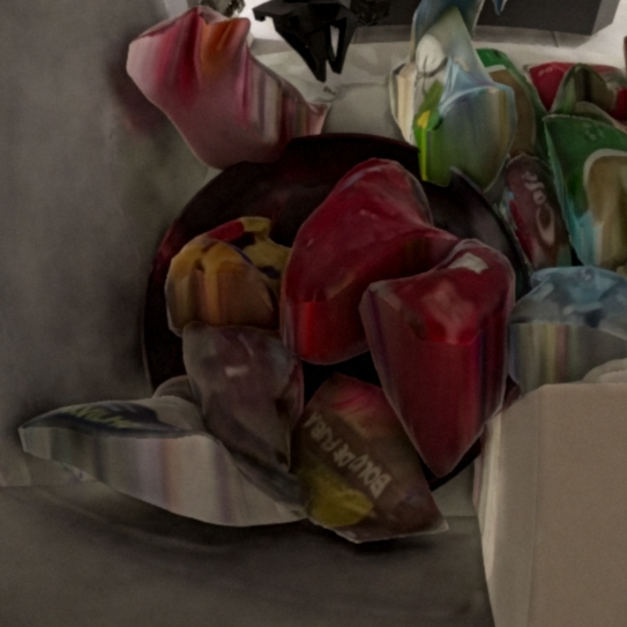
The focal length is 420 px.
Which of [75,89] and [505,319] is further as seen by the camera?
[75,89]

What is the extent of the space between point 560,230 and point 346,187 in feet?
0.53

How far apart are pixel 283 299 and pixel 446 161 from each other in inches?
6.50

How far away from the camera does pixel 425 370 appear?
197mm

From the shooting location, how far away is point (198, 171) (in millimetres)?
420

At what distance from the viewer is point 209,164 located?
367 mm

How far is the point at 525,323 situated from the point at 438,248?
77mm

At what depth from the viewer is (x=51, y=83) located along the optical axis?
228 millimetres

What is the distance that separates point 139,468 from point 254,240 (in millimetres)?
210

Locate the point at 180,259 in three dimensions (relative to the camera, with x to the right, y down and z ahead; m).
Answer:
(-0.091, -0.035, 0.277)

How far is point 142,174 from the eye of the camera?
0.34 m

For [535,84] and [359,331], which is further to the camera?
[535,84]

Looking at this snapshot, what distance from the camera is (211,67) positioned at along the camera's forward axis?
26.6 cm

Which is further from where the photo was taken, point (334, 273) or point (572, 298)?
point (334, 273)

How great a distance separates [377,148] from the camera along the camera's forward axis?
1.130 ft

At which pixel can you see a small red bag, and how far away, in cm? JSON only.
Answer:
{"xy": [417, 340], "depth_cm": 18.9}

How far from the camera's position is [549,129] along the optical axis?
27.1 centimetres

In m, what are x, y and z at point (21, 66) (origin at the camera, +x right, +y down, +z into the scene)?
(-0.205, -0.152, 0.200)
